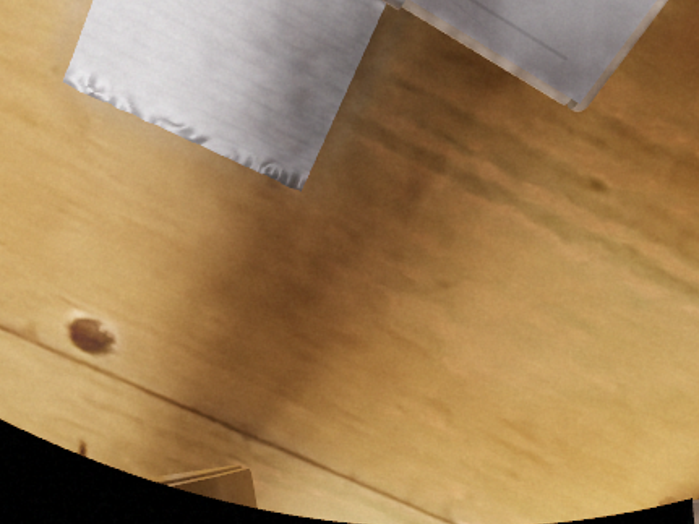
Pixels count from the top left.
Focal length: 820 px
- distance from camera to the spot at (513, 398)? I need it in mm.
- 179 millimeters
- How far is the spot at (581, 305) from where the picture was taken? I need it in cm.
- 16.5 centimeters
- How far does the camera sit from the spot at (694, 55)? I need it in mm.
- 136 millimeters
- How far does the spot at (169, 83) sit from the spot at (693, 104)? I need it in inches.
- 3.7 inches
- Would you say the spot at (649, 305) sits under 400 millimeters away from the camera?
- Yep
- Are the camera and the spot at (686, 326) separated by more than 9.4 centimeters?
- Yep
